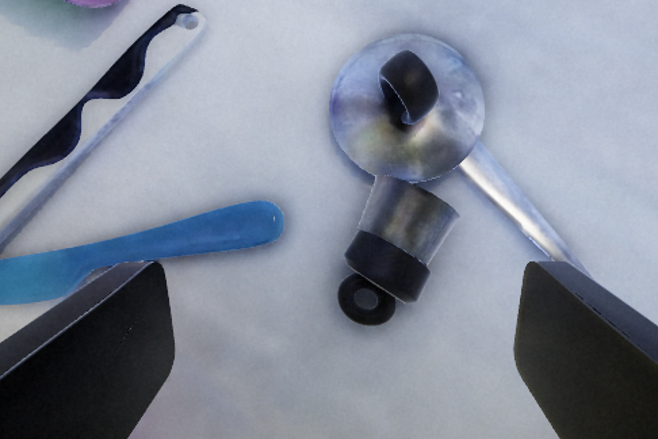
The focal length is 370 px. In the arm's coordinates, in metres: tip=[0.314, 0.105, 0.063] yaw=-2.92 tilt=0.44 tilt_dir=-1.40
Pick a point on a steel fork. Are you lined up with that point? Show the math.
Steel fork: at (497, 186)
Where the gripper would land: (341, 283)
Offset right in the picture ≈ 0.077 m
Offset up in the picture ≈ 0.048 m
Picture right, in the arm's axes = (cos(yaw), sin(yaw)) = (cos(-2.92), sin(-2.92)) = (-0.976, -0.220)
Picture up, in the arm's axes = (-sin(yaw), cos(yaw)) = (0.220, -0.976)
Move = offset right × picture right + offset up × picture up = 0.077 × (-0.976, -0.220) + 0.048 × (0.220, -0.976) = (-0.065, -0.064) m
Target = tip + move = (0.314, 0.105) + (-0.065, -0.064) = (0.249, 0.041) m
Distance to move = √((-0.065)² + (-0.064)²) = 0.091 m
Lined up (within 0.02 m)? 0.091 ≥ 0.02, so no
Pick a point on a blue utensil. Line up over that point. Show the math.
Blue utensil: at (232, 231)
Where the gripper would land: (341, 283)
Offset right in the picture ≈ -0.052 m
Offset up in the picture ≈ 0.024 m
Picture right, in the arm's axes = (cos(yaw), sin(yaw)) = (cos(-2.92), sin(-2.92)) = (-0.976, -0.220)
Picture up, in the arm's axes = (-sin(yaw), cos(yaw)) = (0.220, -0.976)
Move = offset right × picture right + offset up × picture up = -0.052 × (-0.976, -0.220) + 0.024 × (0.220, -0.976) = (0.056, -0.012) m
Target = tip + move = (0.314, 0.105) + (0.056, -0.012) = (0.370, 0.093) m
Distance to move = √(0.056² + (-0.012)²) = 0.057 m
Lined up before the move (within 0.02 m)? 0.057 ≥ 0.02, so no
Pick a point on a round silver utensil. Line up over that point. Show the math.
Round silver utensil: at (432, 114)
Where the gripper would land: (341, 283)
Offset right in the picture ≈ 0.042 m
Offset up in the picture ≈ 0.079 m
Picture right, in the arm's axes = (cos(yaw), sin(yaw)) = (cos(-2.92), sin(-2.92)) = (-0.976, -0.220)
Picture up, in the arm's axes = (-sin(yaw), cos(yaw)) = (0.220, -0.976)
Move = offset right × picture right + offset up × picture up = 0.042 × (-0.976, -0.220) + 0.079 × (0.220, -0.976) = (-0.024, -0.086) m
Target = tip + move = (0.314, 0.105) + (-0.024, -0.086) = (0.290, 0.019) m
Distance to move = √((-0.024)² + (-0.086)²) = 0.089 m
Lined up before the move (within 0.02 m)? 0.089 ≥ 0.02, so no
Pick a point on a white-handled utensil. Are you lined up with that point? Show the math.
White-handled utensil: at (104, 103)
Where the gripper would land: (341, 283)
Offset right in the picture ≈ -0.118 m
Offset up in the picture ≈ 0.087 m
Picture right, in the arm's axes = (cos(yaw), sin(yaw)) = (cos(-2.92), sin(-2.92)) = (-0.976, -0.220)
Picture up, in the arm's axes = (-sin(yaw), cos(yaw)) = (0.220, -0.976)
Move = offset right × picture right + offset up × picture up = -0.118 × (-0.976, -0.220) + 0.087 × (0.220, -0.976) = (0.134, -0.059) m
Target = tip + move = (0.314, 0.105) + (0.134, -0.059) = (0.448, 0.046) m
Distance to move = √(0.134² + (-0.059)²) = 0.146 m
Lined up (within 0.02 m)? 0.146 ≥ 0.02, so no
